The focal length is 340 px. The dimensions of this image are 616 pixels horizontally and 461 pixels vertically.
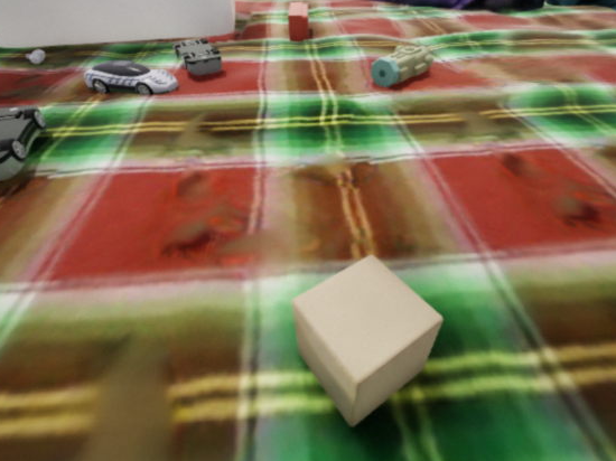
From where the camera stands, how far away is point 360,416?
0.265ft

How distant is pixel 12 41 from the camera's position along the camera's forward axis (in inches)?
13.36

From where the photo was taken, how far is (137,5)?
33.2 centimetres

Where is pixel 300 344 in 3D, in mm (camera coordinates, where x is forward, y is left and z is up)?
(91, 1, -31)

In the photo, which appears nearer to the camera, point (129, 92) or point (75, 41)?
point (129, 92)

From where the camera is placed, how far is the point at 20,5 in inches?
12.64

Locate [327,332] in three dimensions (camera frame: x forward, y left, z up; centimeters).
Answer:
(7.4, -0.5, -2.3)

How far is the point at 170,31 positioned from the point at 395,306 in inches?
14.99

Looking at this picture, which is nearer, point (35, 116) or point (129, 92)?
point (35, 116)

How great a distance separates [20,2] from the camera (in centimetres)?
32.0

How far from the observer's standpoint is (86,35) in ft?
1.126

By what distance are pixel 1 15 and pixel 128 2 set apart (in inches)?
4.34

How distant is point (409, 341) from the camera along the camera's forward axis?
0.072 m

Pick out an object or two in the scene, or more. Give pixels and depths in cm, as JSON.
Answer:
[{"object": "long red toy block", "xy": [298, 20], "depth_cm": 32.8}, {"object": "beige cube", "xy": [346, 318], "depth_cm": 7.7}, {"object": "white toy race car", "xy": [121, 71], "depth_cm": 24.1}]

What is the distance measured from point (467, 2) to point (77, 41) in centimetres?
44.4

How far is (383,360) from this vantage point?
69 mm

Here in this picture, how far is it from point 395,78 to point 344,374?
0.731 ft

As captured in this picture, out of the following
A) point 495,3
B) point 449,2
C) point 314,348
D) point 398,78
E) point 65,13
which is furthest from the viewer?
point 449,2
